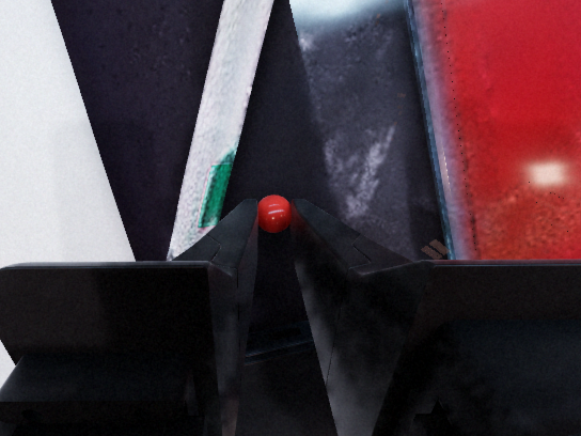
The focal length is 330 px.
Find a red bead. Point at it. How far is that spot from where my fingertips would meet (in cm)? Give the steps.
Where the fingertips would meet: pixel (272, 213), depth ≈ 11.4 cm
Red bead: pixel (276, 221), depth ≈ 10.6 cm
Forward = object depth − fingertip depth = 10.6 − 11.4 = -0.8 cm
Right of the fingertips ≈ 0.1 cm
Down from the fingertips ≈ 0.3 cm
Straight-line distance = √(forward² + right² + down²) = √((-0.8)² + 0.1² + 0.3²) = 0.9 cm
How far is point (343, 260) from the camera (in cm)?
6.6
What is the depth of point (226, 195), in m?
0.129
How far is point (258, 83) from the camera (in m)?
0.120
